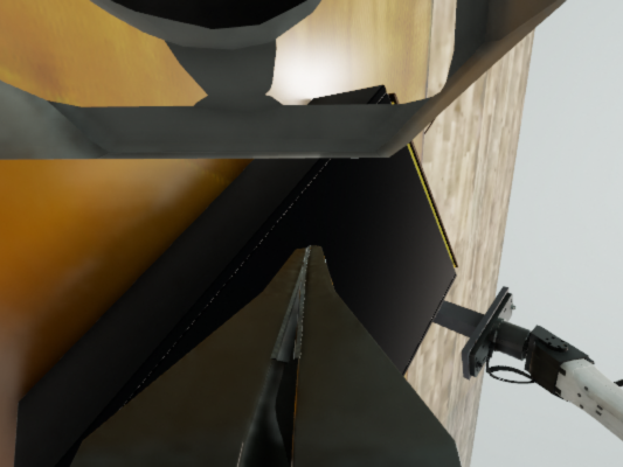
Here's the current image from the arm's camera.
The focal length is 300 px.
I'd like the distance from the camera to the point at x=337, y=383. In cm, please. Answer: Roughly 4.7 cm
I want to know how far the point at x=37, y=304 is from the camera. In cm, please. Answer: Roughly 15.3 cm
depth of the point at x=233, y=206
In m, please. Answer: Roughly 0.176 m
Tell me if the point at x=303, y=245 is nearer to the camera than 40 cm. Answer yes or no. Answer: Yes
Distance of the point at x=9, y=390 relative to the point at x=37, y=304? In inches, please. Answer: Roughly 1.7 in
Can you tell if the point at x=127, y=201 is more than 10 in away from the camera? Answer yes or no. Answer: No
